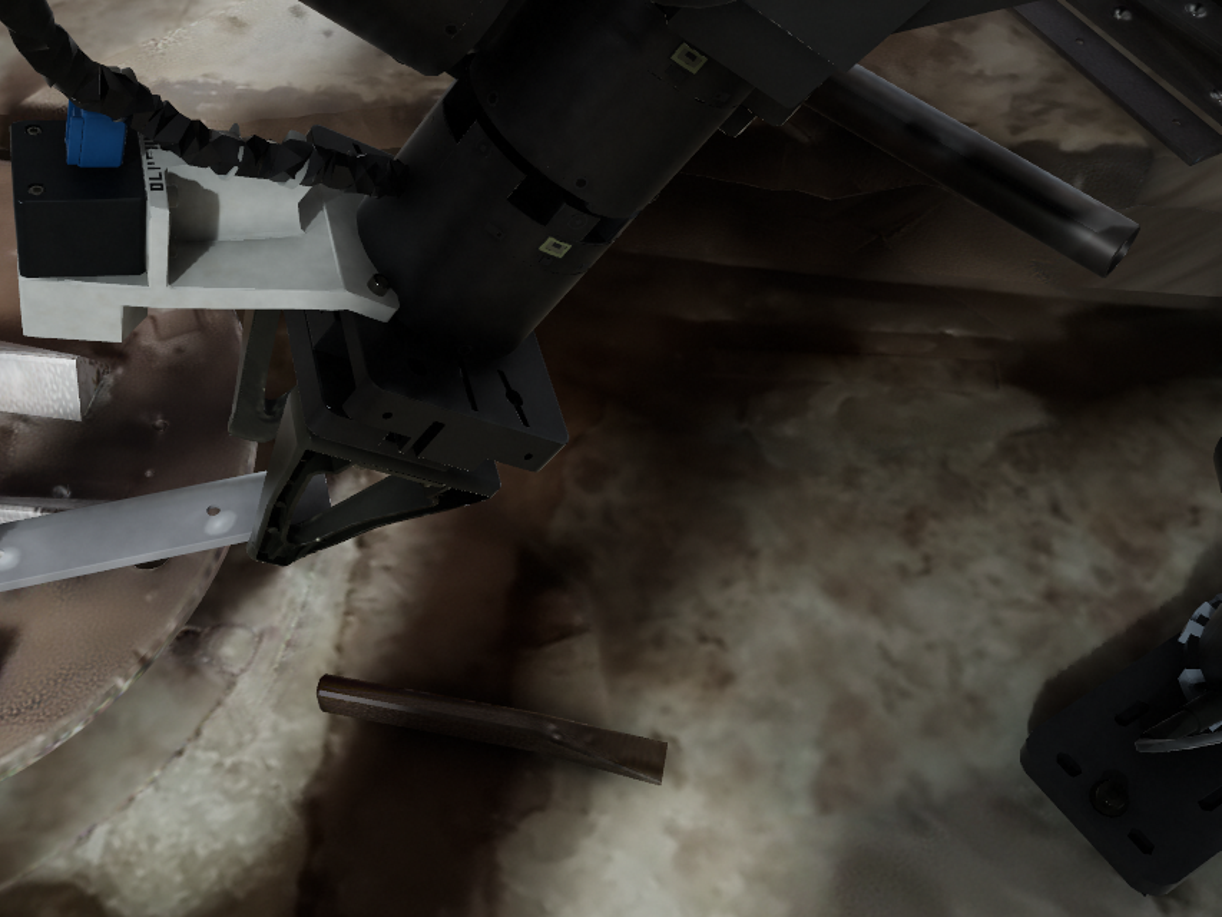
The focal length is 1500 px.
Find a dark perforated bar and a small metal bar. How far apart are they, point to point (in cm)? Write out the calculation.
Dark perforated bar: pixel (1112, 65), depth ≈ 65.9 cm
Small metal bar: pixel (550, 734), depth ≈ 56.9 cm
Difference across the image ≈ 37.5 cm
Depth difference = 65.9 − 56.9 = 9.0 cm
Total distance = √(difference across the image² + depth difference²) = √(37.5² + 9.0²) = 38.6 cm
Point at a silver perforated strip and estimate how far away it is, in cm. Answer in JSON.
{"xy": [80, 543], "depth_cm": 44.9}
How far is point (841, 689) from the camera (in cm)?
59.5
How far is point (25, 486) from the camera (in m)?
0.565
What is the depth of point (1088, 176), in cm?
64.3
